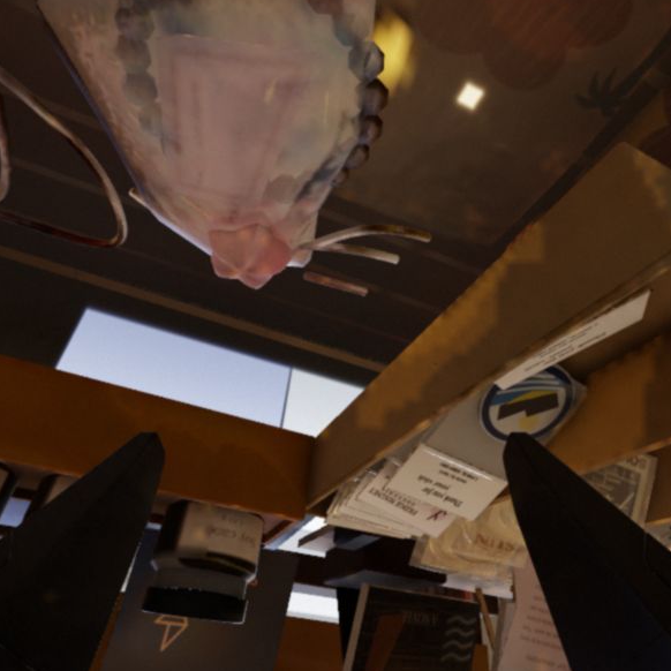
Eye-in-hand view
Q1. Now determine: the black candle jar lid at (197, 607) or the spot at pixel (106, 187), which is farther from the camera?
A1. black candle jar lid at (197, 607)

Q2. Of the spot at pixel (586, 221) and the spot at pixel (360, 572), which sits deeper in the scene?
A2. spot at pixel (360, 572)

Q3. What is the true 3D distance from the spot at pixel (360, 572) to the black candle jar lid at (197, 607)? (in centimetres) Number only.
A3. 22.5

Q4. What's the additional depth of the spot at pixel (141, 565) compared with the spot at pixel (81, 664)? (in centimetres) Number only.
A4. 31.7

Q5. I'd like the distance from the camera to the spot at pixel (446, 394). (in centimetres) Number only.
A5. 18.4

